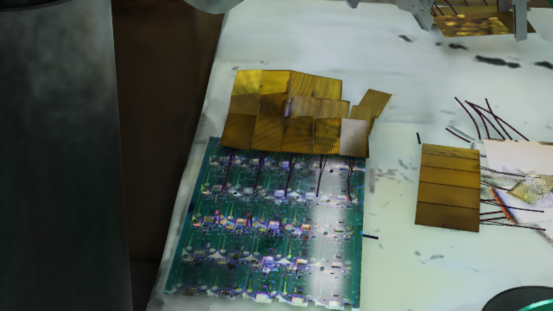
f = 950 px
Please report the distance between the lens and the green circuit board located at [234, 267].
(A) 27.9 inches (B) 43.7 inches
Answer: (A)
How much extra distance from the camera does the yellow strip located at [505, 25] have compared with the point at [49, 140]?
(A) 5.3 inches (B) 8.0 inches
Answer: (B)
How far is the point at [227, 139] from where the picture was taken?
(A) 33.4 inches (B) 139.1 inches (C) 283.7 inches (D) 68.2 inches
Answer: (A)
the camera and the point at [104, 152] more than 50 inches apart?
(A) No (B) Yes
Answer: (A)
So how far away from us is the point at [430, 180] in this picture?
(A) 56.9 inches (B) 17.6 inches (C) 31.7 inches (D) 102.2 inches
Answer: (C)
